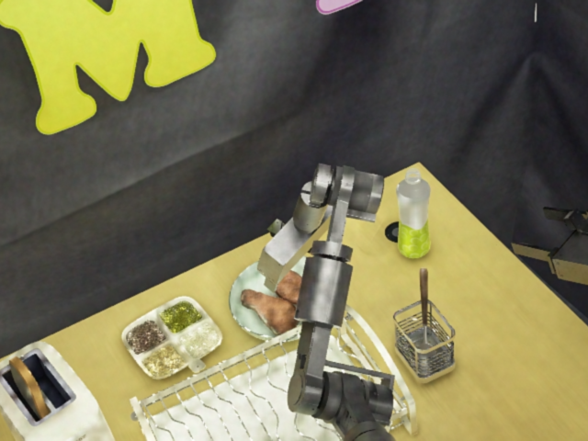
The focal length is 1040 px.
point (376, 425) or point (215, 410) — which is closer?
point (376, 425)

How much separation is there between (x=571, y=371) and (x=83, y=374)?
2.924 feet

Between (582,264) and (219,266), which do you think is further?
(219,266)

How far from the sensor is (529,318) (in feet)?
6.313

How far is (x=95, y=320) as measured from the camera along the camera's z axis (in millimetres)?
2039

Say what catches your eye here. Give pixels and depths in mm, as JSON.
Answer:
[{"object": "white divided tray", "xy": [155, 333], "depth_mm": 1978}, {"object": "spoon", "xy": [424, 301], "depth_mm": 1841}, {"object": "white dish rack", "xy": [142, 424], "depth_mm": 1693}, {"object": "bread slice", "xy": [26, 378], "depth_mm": 1681}, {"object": "metal wire basket", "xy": [407, 354], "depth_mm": 1847}]

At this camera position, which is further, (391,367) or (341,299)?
(391,367)

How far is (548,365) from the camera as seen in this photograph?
184.7 cm

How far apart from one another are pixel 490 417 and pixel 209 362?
51.9 centimetres

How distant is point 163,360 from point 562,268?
739 mm

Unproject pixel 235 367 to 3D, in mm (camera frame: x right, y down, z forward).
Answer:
(-108, 272, 1919)

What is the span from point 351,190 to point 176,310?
24.30 inches

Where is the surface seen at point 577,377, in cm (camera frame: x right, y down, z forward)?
(49.4, 27.3, 182.3)

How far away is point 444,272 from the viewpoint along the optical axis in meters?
2.025

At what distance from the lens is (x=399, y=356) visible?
6.218ft

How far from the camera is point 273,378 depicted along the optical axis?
6.188ft

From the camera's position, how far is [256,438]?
179.8 centimetres

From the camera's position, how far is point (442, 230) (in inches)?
82.84
